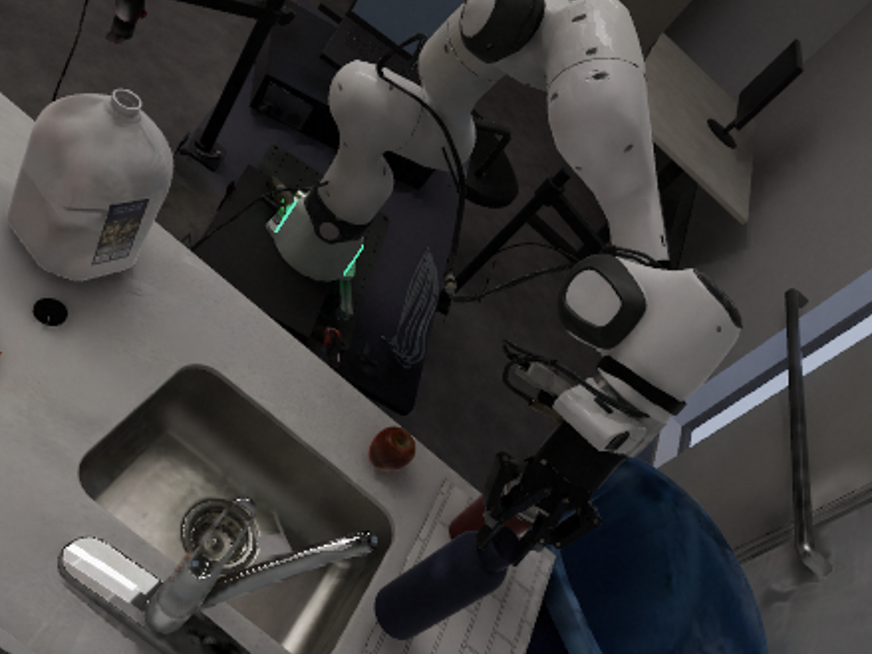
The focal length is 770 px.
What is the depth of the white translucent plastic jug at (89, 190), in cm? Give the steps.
Physical span ≈ 25.0 cm
Edges: (61, 275), (123, 89)
Apparent span = √((123 - 61)² + (275 - 89)²) = 196 px
Depth = focal length × physical span / apparent span = 770 × 25.0 / 196 = 98.2 cm
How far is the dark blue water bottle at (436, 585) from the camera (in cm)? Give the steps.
Physical span ≈ 6.8 cm
Edges: (421, 562), (454, 612)
Apparent span = √((454 - 421)² + (612 - 562)²) = 60 px
Depth = focal length × physical span / apparent span = 770 × 6.8 / 60 = 87.3 cm
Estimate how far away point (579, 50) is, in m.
0.831
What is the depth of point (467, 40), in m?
0.927
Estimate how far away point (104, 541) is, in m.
0.843
